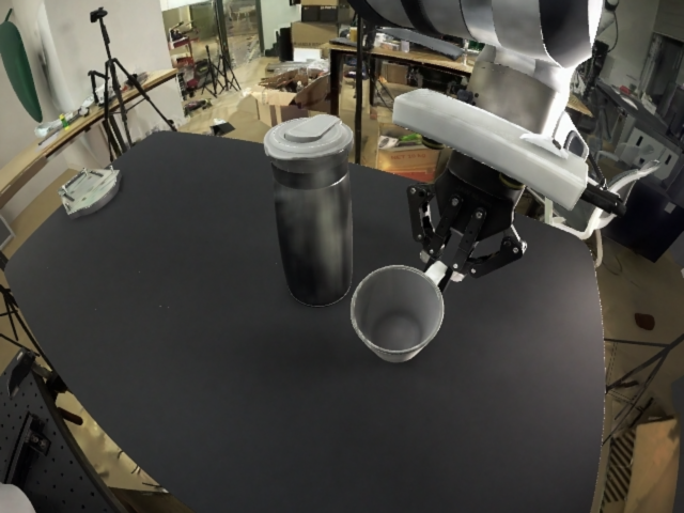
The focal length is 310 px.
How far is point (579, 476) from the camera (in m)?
0.24
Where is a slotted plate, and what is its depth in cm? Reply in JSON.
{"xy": [102, 190], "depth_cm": 59.4}
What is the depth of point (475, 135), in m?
0.16
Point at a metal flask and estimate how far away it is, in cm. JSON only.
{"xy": [325, 279], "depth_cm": 37.6}
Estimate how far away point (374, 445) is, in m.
0.30
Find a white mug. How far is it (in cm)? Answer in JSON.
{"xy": [415, 309], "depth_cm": 35.3}
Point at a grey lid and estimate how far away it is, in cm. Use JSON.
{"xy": [308, 134], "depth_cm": 26.5}
